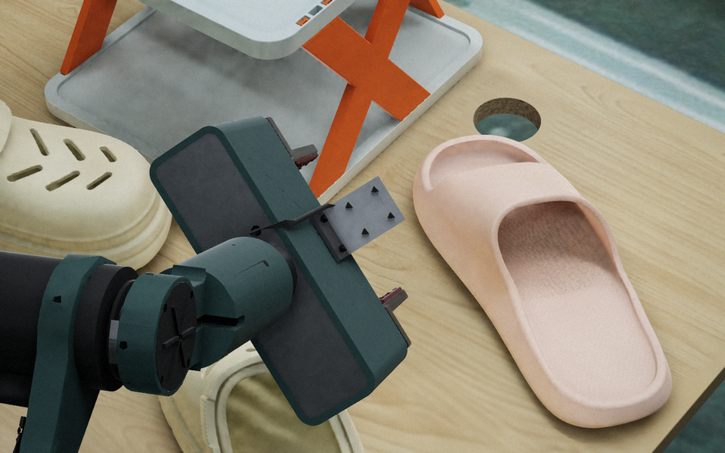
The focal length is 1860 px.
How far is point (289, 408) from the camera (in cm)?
117.0
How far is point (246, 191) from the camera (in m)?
0.914
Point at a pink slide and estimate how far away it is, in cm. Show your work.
Pixel: (567, 257)
Edge pixels: (489, 317), (612, 233)
Size in pixels = √((612 - 489)² + (317 - 233)²) = 149 px
Physical size ≈ 9.9 cm
Distance = focal length × physical size / size in pixels = 1860 × 9.9 / 149 = 123.6 cm
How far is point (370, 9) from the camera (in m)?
1.469
